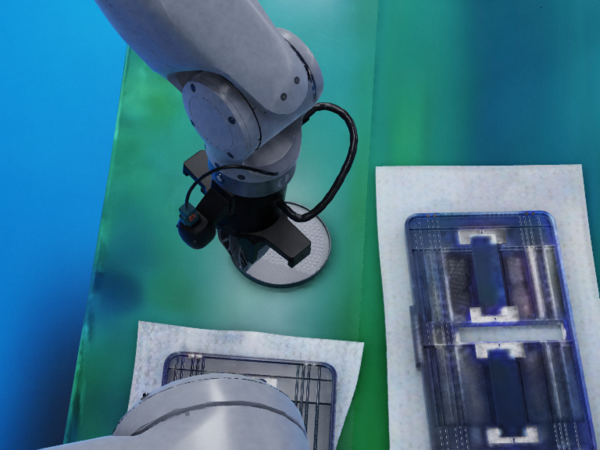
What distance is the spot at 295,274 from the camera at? Roughly 1.65 meters.
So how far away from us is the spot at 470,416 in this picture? Roughly 1.57 meters.
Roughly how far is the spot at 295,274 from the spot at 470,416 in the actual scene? Roughly 0.22 meters.
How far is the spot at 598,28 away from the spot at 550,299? Roughly 0.37 meters.
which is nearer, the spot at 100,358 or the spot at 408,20 The spot at 100,358.
